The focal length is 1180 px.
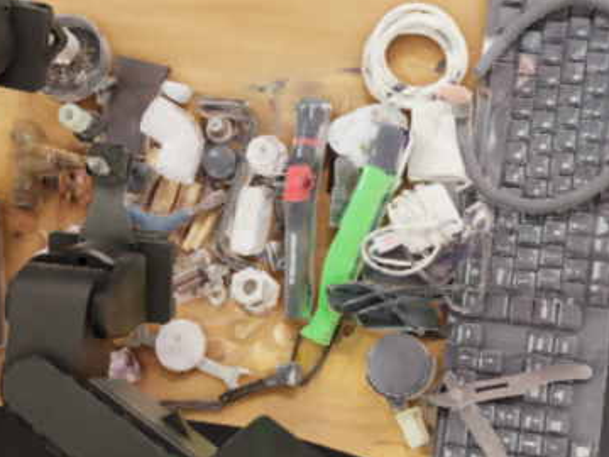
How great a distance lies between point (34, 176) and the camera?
41.45 inches

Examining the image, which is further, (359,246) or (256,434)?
(359,246)

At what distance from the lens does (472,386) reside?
36.81 inches

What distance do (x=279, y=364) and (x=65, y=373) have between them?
0.769 feet

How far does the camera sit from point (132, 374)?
3.323 ft

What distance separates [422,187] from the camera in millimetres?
954

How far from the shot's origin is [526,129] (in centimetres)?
96.6

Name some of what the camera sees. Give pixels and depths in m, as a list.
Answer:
- riveted metal strips [550, 373]: 0.927 m
- white pvc elbow [188, 151]: 1.016 m
- black gas lighter [317, 126]: 1.001 m

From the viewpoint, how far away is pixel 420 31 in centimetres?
100.6

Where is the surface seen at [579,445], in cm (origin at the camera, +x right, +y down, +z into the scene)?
(21.3, 16.9, 91.3)

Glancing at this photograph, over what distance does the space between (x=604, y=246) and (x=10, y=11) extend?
498 mm

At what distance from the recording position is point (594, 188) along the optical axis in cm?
93.7

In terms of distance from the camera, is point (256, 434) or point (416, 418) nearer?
point (256, 434)

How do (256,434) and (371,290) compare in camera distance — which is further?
(371,290)

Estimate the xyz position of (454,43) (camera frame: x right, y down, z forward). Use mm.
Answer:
(124, -153, 987)

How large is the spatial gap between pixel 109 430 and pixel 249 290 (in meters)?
0.24

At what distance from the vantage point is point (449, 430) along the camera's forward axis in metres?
0.94

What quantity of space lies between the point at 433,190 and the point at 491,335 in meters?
0.13
